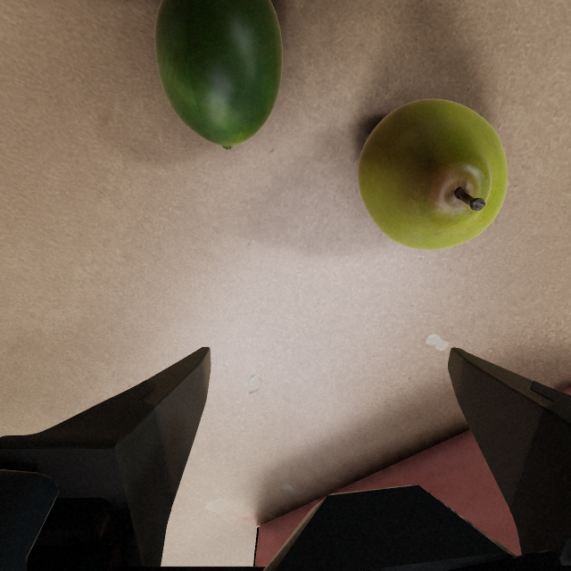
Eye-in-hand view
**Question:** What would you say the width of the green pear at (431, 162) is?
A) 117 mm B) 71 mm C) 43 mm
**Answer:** B) 71 mm

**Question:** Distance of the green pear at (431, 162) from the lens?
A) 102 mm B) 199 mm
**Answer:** B) 199 mm

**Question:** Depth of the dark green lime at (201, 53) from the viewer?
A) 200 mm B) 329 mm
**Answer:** A) 200 mm

